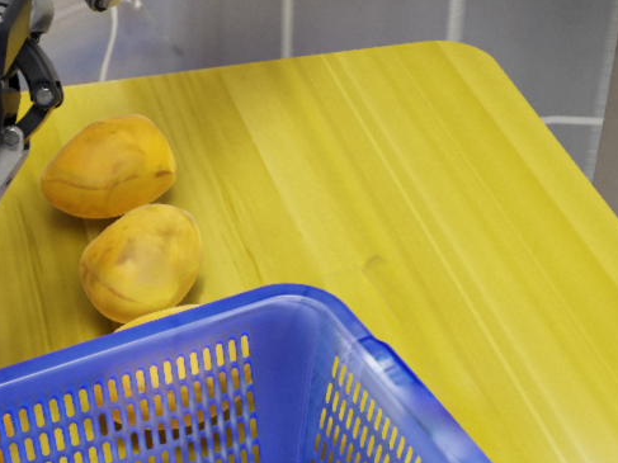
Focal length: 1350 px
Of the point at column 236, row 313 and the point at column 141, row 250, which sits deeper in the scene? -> The point at column 141, row 250.
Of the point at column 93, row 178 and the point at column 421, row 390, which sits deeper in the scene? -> The point at column 93, row 178.
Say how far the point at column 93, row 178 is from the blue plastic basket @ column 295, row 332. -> About 249 millimetres.
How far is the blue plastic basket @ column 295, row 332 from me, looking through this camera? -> About 694 millimetres.
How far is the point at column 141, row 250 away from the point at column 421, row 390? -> About 238 millimetres.
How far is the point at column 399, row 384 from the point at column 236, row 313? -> About 95 millimetres.
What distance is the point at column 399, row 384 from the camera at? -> About 634 millimetres.
